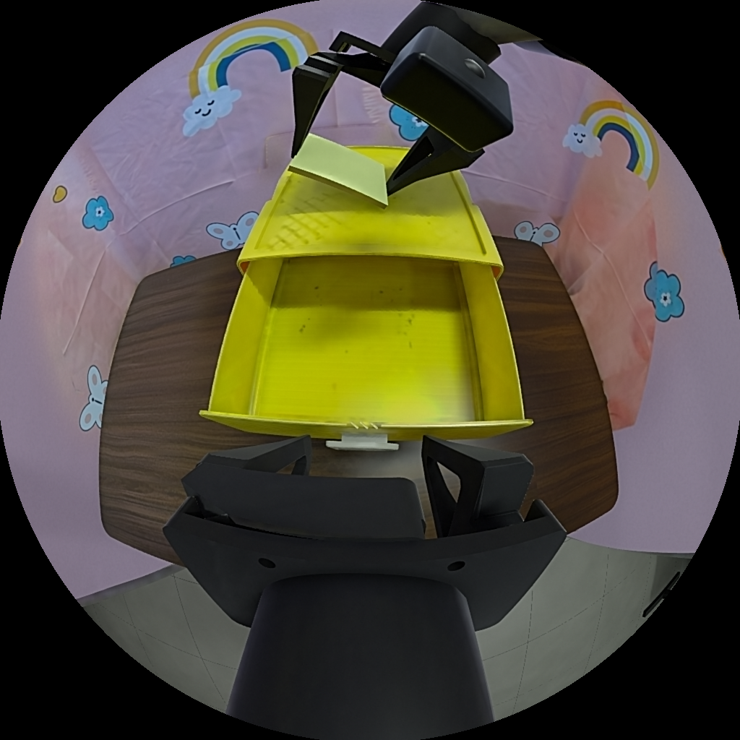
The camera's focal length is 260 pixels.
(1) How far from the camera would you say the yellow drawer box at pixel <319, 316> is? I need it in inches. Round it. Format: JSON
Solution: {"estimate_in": 8}
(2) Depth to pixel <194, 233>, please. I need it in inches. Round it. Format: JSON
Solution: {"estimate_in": 15}
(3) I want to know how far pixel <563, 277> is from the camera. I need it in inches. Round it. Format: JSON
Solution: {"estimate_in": 17}
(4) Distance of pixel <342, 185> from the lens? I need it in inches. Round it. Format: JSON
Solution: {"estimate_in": 6}
